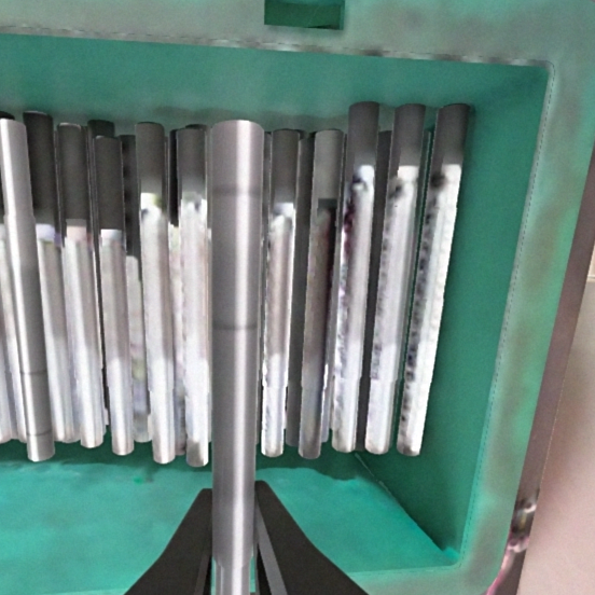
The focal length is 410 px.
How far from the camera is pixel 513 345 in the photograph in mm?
148

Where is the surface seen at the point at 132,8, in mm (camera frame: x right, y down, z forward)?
(-43, -72, 109)

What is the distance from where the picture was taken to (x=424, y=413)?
7.00 inches

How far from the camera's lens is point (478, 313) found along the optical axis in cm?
15.8

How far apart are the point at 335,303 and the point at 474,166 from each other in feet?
0.23

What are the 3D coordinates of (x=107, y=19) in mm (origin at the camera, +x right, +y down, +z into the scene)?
(-50, -69, 108)

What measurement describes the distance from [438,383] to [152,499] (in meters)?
0.14

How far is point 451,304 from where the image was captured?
0.17 meters

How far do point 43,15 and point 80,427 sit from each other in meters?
0.15

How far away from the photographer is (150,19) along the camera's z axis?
0.11 m

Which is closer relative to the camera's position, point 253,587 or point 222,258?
point 222,258

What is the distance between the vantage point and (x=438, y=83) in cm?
14.6

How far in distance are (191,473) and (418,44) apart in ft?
0.66

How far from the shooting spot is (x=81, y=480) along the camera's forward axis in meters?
0.19

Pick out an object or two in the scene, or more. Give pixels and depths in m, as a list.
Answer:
- metal rod (26,230): 0.150 m
- metal shaft (411,144): 0.163 m
- steel rod (244,205): 0.085 m

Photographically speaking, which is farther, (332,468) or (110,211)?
(332,468)

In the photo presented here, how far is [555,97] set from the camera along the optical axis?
0.458 ft

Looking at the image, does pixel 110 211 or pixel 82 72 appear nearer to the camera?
pixel 82 72
